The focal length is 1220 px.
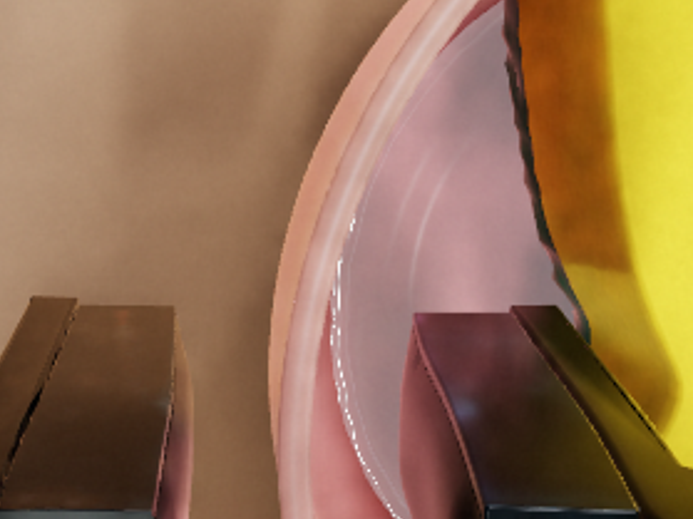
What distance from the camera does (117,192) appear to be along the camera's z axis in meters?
0.16

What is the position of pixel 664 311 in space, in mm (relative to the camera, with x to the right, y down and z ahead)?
(32, 5, 127)

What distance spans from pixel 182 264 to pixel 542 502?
9.3cm

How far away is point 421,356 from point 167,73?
0.07 meters

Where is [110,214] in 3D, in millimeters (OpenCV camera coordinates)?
(-32, -6, 164)

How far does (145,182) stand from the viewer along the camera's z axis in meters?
0.16

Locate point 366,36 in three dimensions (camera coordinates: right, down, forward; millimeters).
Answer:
(3, -31, 170)

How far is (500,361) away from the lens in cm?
11.1

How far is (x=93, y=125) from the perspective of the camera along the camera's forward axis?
0.16 meters

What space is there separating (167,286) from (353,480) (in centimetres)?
3.7

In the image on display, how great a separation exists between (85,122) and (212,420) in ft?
0.15

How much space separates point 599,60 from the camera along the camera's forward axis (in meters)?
0.12

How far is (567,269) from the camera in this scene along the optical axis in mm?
146

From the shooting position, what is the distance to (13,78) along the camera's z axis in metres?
0.16

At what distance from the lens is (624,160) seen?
0.12m

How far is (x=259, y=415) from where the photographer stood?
0.582 ft

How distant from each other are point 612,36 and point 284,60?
0.06 meters
